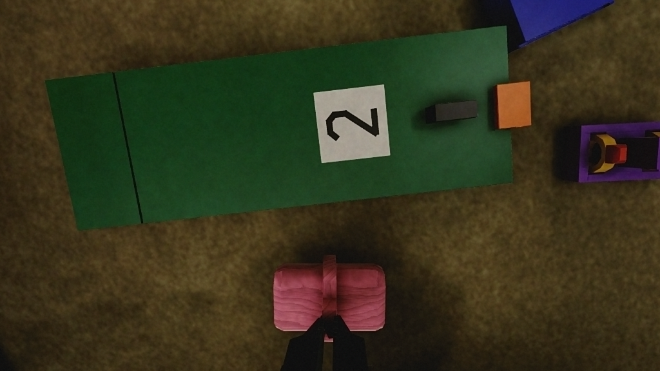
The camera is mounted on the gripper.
1. Need the closer of the point at (x=433, y=269) and the long green box at (x=291, y=118) to the camera.
Looks like the long green box at (x=291, y=118).
2. Going by depth from the camera, is the pink block at (x=299, y=296) the nearer one relative to the point at (x=63, y=339)?
yes
3. How far is the pink block at (x=299, y=296) to the ruby ring at (x=612, y=151)? No need to be exact.
Somewhere around 9 in.
4. How far is the long green box at (x=291, y=118) to the point at (x=376, y=281)? No need to be exact.
4 in
